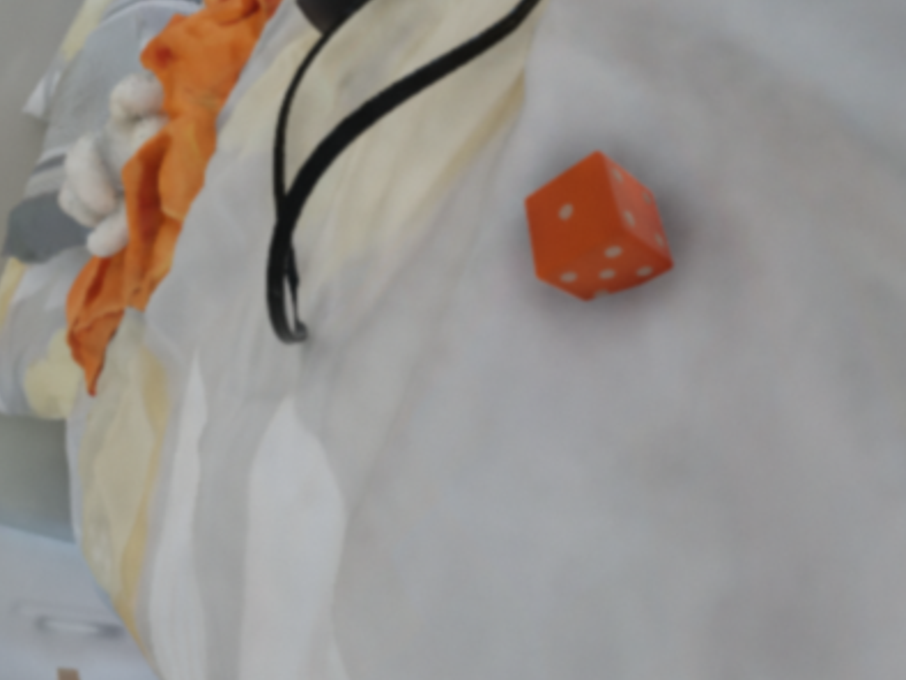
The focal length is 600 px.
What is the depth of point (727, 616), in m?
0.070
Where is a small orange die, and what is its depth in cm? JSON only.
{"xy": [612, 235], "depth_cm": 8.2}
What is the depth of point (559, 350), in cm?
9.7
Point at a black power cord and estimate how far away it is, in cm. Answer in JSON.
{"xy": [380, 104], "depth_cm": 12.4}
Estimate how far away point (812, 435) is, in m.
0.068
